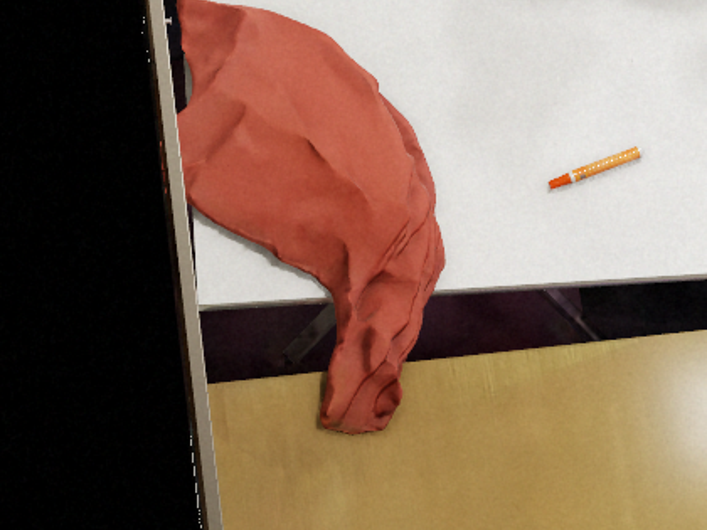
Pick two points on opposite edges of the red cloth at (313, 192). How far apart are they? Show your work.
True size ≈ 26.6 cm
Edges: (241, 237), (413, 132)
Size in the image = √((413 - 241)² + (237 - 132)²) = 202 px
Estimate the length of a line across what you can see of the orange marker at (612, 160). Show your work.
True size ≈ 10.4 cm
Edges: (570, 177), (644, 149)
Size in the image = √((644 - 570)² + (177 - 149)²) = 79 px
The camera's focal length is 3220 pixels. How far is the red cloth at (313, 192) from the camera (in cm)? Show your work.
Distance from the camera = focal length × true size / size in the image = 3220 × 26.6 / 202 = 424.0 cm
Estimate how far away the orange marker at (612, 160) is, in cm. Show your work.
Distance from the camera = focal length × true size / size in the image = 3220 × 10.4 / 79 = 423.9 cm
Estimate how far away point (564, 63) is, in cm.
421.8
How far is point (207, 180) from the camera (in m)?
4.139
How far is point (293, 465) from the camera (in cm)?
402.4
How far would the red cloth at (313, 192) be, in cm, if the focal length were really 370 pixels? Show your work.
Distance from the camera = focal length × true size / size in the image = 370 × 26.6 / 202 = 48.7 cm
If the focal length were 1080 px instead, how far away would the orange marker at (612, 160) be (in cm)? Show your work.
Distance from the camera = focal length × true size / size in the image = 1080 × 10.4 / 79 = 142.2 cm
